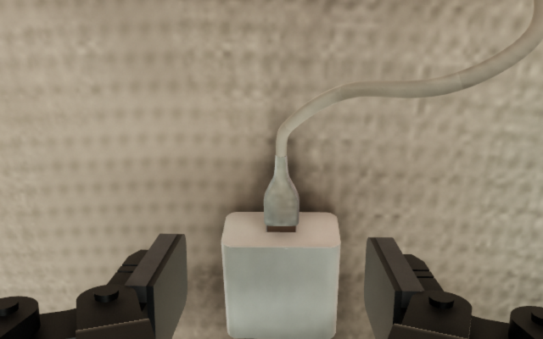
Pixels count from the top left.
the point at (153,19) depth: 20.4 cm
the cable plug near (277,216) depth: 22.1 cm
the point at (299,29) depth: 20.3 cm
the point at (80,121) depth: 22.4 cm
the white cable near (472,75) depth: 12.1 cm
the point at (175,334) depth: 27.7 cm
